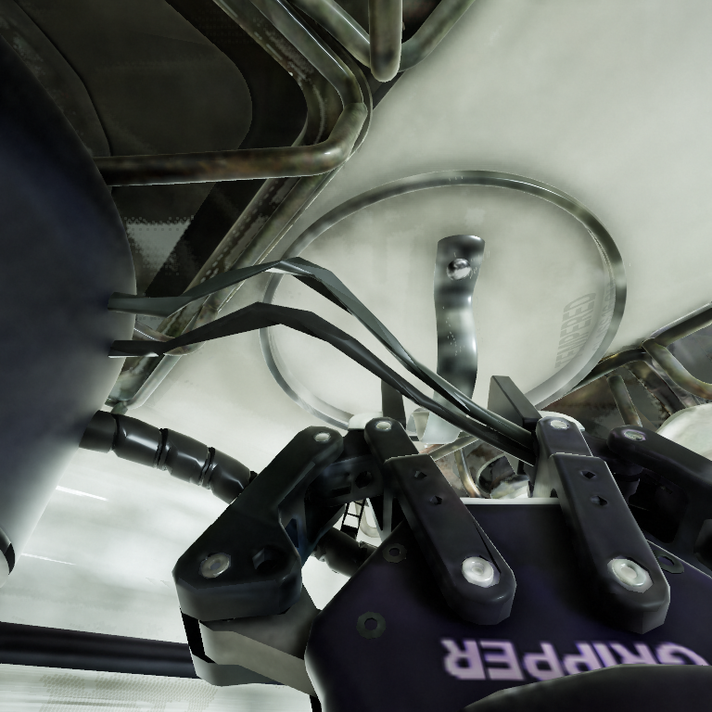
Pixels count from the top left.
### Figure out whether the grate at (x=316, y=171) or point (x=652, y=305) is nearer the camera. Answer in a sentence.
The closer one is the grate at (x=316, y=171).

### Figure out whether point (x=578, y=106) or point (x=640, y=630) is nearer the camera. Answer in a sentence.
The closer one is point (x=640, y=630).

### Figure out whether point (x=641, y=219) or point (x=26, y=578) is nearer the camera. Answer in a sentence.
The closer one is point (x=641, y=219).

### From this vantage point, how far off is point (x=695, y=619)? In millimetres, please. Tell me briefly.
About 68 millimeters from the camera.

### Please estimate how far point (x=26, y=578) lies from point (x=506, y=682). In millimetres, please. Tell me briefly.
About 281 millimeters.

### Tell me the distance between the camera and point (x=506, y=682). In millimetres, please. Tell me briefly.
60 millimeters, roughly.

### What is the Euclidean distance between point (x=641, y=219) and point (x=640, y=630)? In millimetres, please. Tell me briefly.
Somewhere around 148 millimeters.

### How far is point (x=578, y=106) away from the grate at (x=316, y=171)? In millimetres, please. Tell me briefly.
88 millimeters or so.

